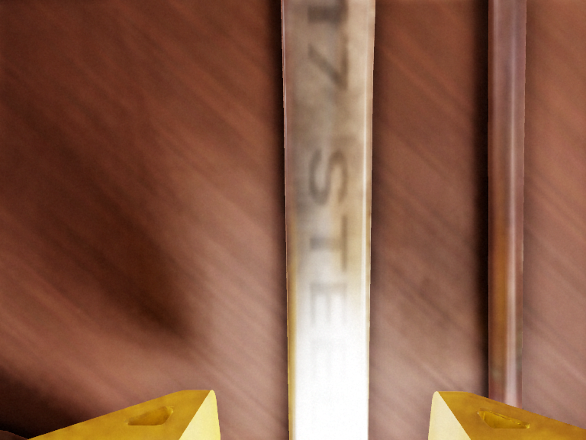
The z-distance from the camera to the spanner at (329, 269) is 3.6 inches.
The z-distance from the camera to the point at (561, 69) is 3.6 inches.
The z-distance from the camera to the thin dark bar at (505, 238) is 3.5 inches.
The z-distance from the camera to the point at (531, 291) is 3.8 inches.
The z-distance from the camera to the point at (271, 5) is 3.6 inches.
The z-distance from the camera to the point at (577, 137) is 3.6 inches.
